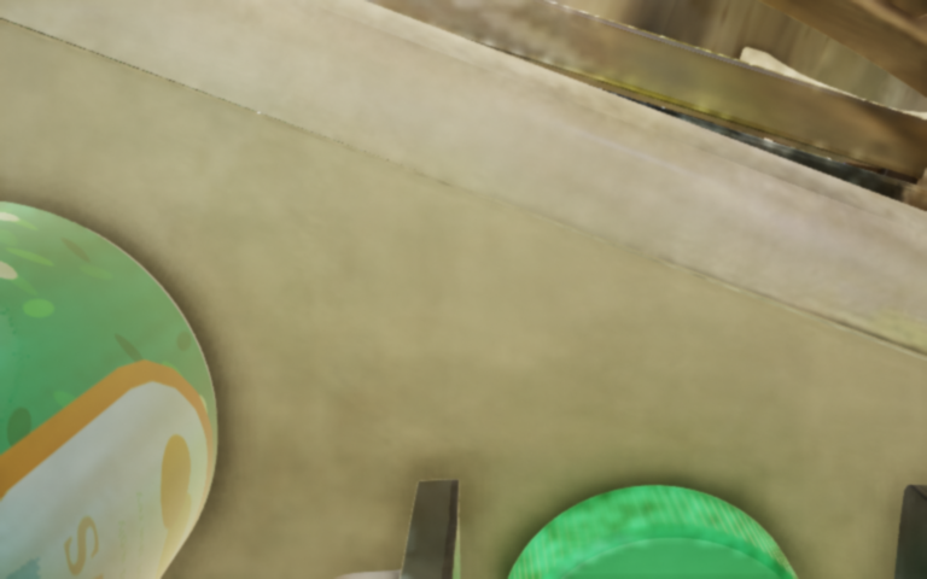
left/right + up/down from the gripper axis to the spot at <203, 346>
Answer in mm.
85 mm to the left, 27 mm up
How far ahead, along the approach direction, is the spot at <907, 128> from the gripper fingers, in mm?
339 mm
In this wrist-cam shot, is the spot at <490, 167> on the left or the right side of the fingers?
left
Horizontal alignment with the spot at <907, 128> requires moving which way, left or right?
right
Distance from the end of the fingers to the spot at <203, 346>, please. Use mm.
90 mm
